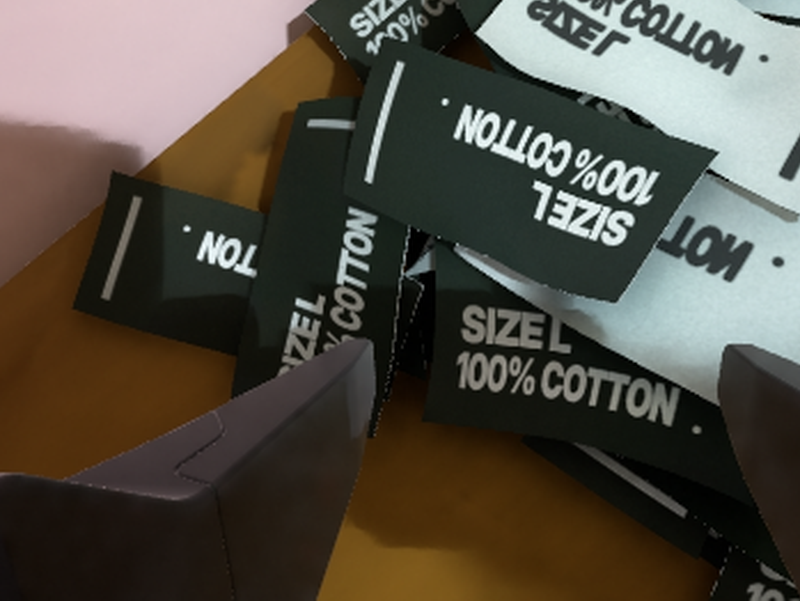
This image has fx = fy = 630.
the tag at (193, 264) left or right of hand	Left
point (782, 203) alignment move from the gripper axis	5 centimetres right / 2 centimetres up
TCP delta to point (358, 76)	5 centimetres left / 4 centimetres up / 11 centimetres forward
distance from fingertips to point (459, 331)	6 centimetres
